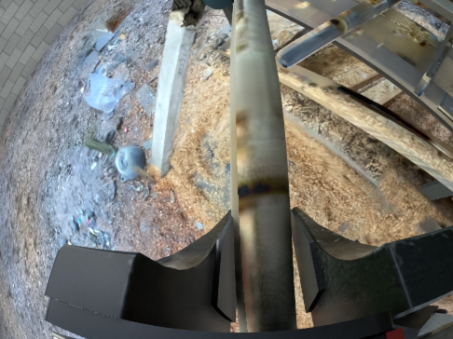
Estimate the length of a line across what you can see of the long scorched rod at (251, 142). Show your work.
True span ≈ 3.3 cm
Edge pixels: (230, 144), (286, 140)
Span in pixels = √((286 - 230)² + (144 - 140)²) = 56 px
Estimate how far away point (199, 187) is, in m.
1.15
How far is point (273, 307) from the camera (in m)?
0.10
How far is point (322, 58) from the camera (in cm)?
122.6
